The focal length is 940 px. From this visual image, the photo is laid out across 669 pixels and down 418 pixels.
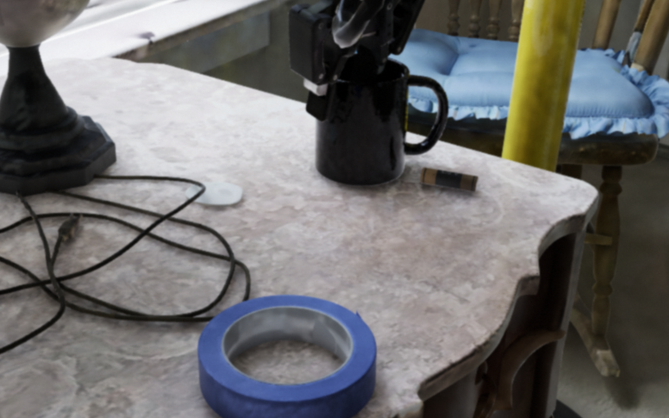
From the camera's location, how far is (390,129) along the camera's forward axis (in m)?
0.801

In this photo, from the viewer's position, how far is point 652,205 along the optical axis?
79.55 inches

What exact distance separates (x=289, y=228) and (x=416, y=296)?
13.3 cm

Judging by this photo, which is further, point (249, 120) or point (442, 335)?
point (249, 120)

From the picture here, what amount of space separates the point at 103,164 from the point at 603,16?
3.430 feet

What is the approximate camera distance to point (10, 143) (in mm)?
792

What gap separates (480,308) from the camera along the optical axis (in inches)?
25.93

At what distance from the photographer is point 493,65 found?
1.449m

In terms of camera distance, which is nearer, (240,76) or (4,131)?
(4,131)

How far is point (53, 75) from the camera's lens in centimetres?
104.1

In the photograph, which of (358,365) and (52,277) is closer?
(358,365)

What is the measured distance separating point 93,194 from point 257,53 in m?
0.832

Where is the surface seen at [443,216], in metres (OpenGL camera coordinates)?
(0.090, -0.006, -0.776)

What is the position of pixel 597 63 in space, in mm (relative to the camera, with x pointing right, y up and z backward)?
(406, 225, -1446)

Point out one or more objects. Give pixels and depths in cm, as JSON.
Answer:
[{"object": "black cable", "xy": [69, 230], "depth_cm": 71.9}, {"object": "lamp", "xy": [47, 146], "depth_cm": 79.8}, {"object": "blue tape roll", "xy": [218, 376], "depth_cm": 54.2}, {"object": "battery", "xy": [443, 179], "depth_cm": 81.6}]

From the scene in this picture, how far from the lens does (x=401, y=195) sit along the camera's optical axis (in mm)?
809

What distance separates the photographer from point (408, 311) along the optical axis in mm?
652

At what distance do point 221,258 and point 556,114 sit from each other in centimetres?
48.3
